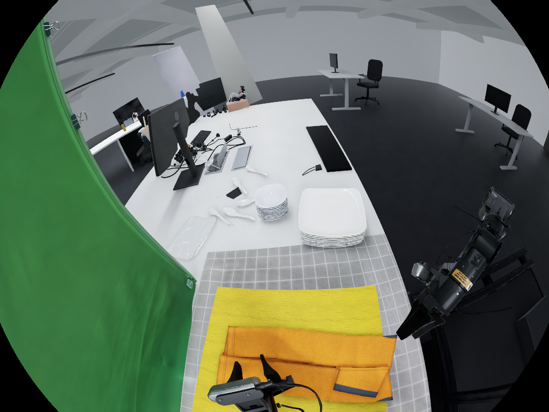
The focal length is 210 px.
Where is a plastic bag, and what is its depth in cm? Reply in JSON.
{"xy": [193, 226], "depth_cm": 83.5}
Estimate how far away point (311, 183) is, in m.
0.956
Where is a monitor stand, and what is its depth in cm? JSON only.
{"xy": [187, 174], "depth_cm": 118.2}
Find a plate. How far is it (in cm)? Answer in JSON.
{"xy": [345, 204], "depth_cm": 73.2}
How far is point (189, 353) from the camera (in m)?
0.460
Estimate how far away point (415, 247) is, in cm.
138.6
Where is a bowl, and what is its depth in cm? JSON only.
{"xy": [277, 194], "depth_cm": 81.8}
